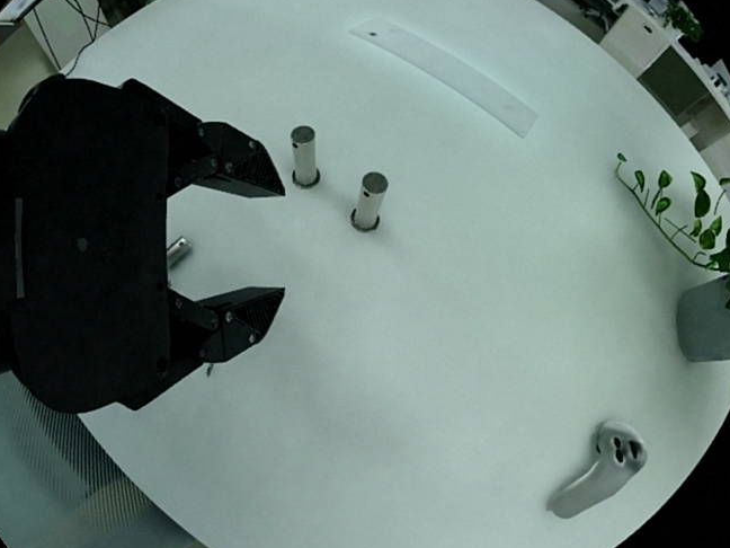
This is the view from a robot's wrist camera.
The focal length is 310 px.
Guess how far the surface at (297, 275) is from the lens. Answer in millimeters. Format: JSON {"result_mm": 264}
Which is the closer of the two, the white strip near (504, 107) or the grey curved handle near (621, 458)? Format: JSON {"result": "grey curved handle"}
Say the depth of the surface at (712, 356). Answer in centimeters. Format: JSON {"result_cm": 24.0}
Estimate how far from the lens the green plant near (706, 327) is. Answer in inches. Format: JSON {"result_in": 9.6}
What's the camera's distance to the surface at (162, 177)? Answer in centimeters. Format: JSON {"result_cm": 7.2}
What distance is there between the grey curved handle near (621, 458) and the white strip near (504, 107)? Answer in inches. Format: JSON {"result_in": 17.3}
